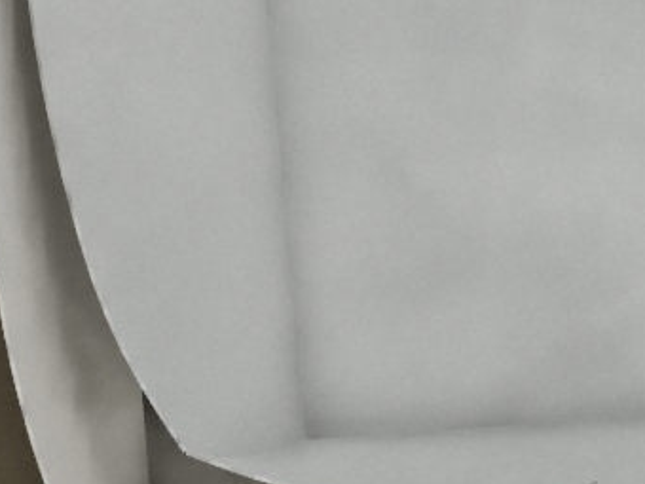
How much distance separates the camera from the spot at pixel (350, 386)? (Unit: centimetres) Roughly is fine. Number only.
53
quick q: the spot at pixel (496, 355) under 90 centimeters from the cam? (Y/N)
Y.
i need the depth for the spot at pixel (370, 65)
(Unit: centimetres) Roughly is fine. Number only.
54
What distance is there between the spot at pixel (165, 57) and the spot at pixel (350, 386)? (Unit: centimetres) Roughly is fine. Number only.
4
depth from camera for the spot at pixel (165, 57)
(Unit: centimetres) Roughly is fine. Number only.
52
